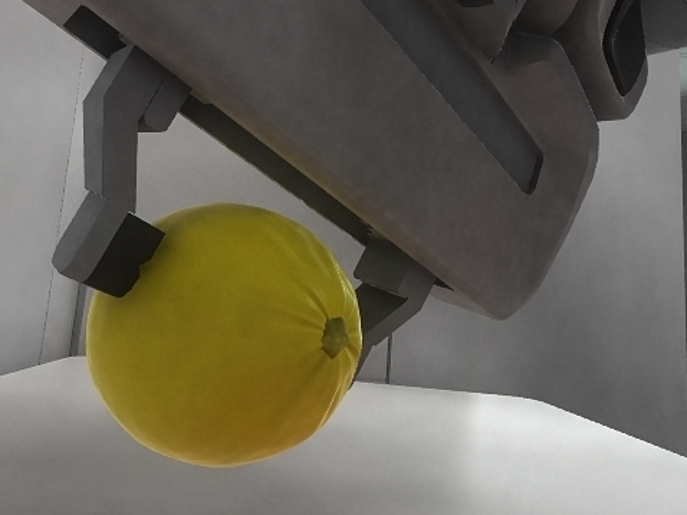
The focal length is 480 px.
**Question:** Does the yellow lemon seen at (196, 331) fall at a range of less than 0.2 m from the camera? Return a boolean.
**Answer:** true

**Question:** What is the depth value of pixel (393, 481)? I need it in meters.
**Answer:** 0.282 m

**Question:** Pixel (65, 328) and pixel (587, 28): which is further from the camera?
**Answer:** pixel (65, 328)

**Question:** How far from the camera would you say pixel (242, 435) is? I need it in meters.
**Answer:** 0.096 m

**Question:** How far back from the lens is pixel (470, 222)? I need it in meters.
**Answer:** 0.152 m

